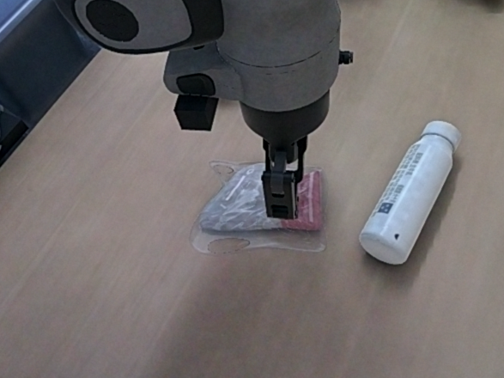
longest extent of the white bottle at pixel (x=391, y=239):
15.4 centimeters.
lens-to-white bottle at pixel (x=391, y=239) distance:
45.0 centimeters.
